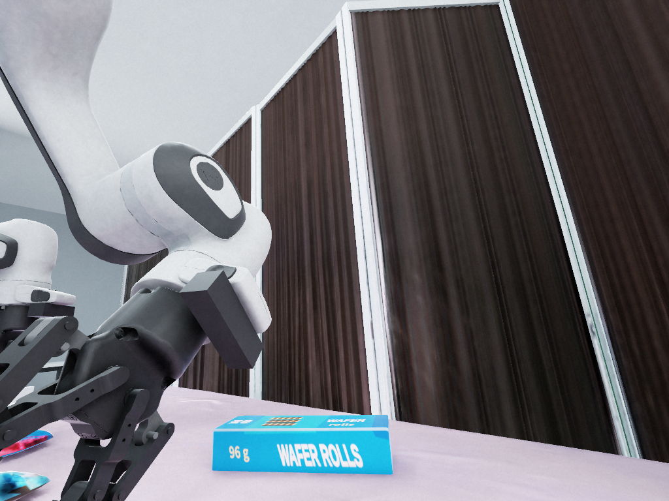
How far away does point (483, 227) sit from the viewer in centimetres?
65.3

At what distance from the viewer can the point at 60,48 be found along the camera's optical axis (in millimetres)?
283

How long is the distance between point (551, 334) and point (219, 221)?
652 millimetres

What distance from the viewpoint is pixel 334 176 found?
776 mm

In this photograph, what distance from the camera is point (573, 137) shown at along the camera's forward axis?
0.635 meters

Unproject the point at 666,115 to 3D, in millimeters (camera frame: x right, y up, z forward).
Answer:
(549, 224, 494)

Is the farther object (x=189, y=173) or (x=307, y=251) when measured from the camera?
(x=307, y=251)

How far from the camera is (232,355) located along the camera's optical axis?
0.840ft

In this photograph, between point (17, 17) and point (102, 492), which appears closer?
point (102, 492)

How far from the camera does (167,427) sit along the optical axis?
248 mm

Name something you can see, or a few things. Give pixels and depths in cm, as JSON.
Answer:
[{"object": "blue cookie box", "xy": [347, 440], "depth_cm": 31.9}]

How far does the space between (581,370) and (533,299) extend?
15.4cm

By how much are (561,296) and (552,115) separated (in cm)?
41.1

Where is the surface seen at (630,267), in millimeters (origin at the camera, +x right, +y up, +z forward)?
(536, -30, 539)

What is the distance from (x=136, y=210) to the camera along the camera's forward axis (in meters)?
0.286

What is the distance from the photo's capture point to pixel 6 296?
0.571 metres

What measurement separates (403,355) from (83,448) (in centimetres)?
49.1

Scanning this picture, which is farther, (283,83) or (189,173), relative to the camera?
(283,83)
